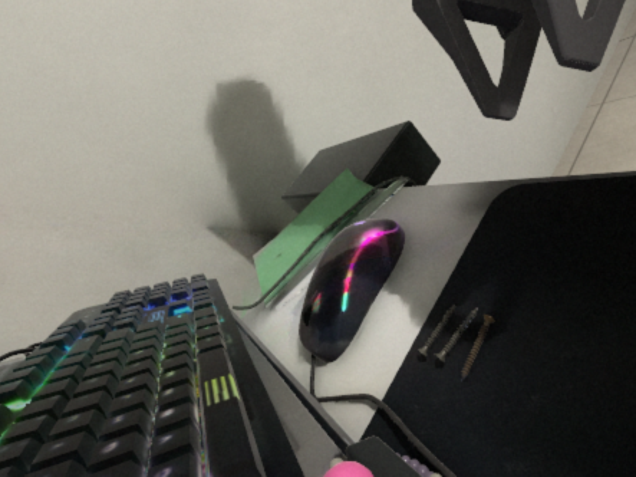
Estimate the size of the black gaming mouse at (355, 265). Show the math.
Physical size ≈ 12.6 cm
Endpoints: (307, 349), (383, 218)
Size in pixels = √((383 - 307)² + (349 - 218)²) = 151 px
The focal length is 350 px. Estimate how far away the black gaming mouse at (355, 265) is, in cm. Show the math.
Depth = focal length × physical size / size in pixels = 350 × 12.6 / 151 = 29.2 cm
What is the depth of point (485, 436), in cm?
16.0
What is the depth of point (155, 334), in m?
0.254
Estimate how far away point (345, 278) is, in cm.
27.5
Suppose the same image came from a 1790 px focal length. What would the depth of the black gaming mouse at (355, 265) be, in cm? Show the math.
Depth = focal length × physical size / size in pixels = 1790 × 12.6 / 151 = 149.4 cm
